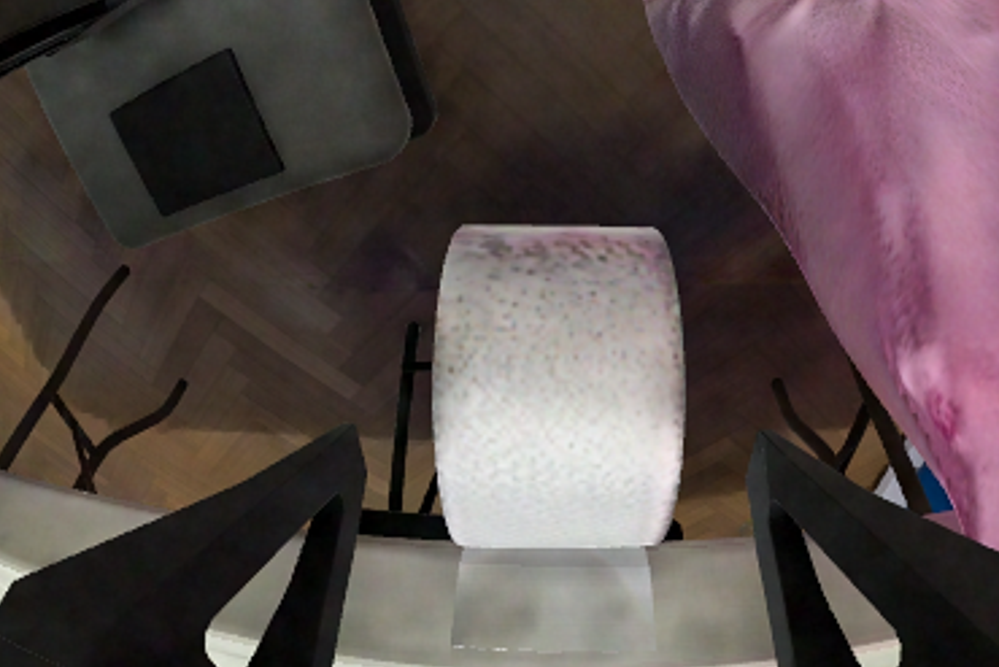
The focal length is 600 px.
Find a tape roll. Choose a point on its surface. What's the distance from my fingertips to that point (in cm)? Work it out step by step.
Where the fingertips would meet: pixel (556, 455), depth ~ 11.6 cm
Tape roll: pixel (598, 471), depth ~ 11.4 cm
Forward = object depth - fingertip depth = 11.4 - 11.6 = -0.2 cm
Right of the fingertips ~ 0.8 cm
Down from the fingertips ~ 0.3 cm
Total distance = sqrt(forward**2 + right**2 + down**2) = sqrt((-0.2)**2 + 0.8**2 + 0.3**2) = 0.9 cm
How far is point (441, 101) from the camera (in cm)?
73.8
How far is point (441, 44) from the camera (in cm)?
69.1
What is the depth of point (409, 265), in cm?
89.6
